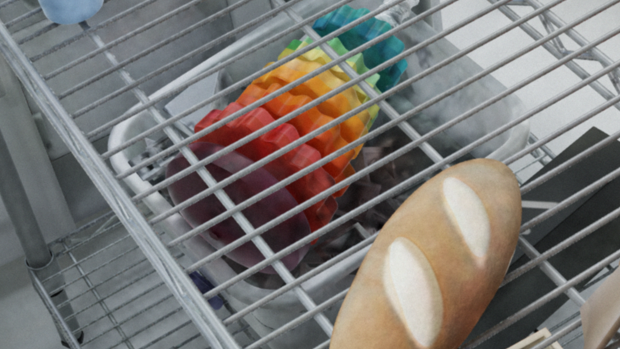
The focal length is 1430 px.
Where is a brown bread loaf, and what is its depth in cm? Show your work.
Location: (457, 208)
Edges: (369, 249), (478, 319)
Size in the image = sqrt((478 - 369)**2 + (319 - 249)**2) = 130 px
Actual size ~ 5.8 cm
Distance = focal length * actual size / size in the image = 1430 * 5.8 / 130 = 63.8 cm
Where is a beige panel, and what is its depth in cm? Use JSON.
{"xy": [602, 321], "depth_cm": 61.1}
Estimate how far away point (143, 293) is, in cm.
146.4
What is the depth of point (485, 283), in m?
0.63
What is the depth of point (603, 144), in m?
0.73
